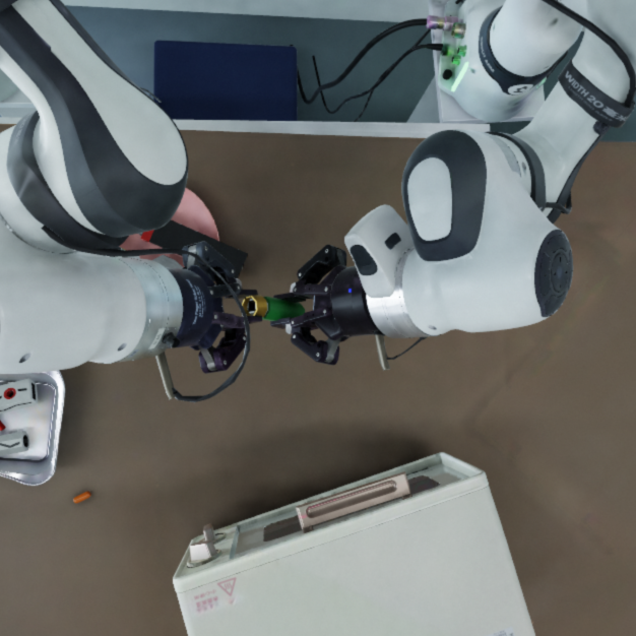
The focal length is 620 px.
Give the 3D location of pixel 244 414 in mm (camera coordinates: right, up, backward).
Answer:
(-103, -135, -877)

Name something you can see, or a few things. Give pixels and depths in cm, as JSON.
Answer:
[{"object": "white oven", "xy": [310, 587], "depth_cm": 66.8}]

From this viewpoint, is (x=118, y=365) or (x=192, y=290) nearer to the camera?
(x=192, y=290)

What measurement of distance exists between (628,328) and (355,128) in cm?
50.9

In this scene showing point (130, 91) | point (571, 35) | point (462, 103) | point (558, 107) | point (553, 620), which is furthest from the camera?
point (462, 103)

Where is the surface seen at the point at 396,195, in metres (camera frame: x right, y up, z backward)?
(0.116, 0.181, -0.917)

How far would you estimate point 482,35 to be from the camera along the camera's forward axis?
93.0 cm

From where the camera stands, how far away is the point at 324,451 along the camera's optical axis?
88.3cm

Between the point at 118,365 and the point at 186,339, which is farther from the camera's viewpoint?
the point at 118,365

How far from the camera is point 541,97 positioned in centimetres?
106.2

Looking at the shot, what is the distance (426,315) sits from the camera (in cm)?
56.1

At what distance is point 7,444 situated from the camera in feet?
2.685

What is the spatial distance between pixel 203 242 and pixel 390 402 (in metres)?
0.395

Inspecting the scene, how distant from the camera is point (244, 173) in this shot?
899 mm

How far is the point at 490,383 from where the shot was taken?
35.49 inches

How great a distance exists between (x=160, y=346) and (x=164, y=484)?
0.395 m

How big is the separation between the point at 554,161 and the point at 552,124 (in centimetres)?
3.3

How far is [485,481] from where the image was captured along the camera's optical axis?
27.28 inches
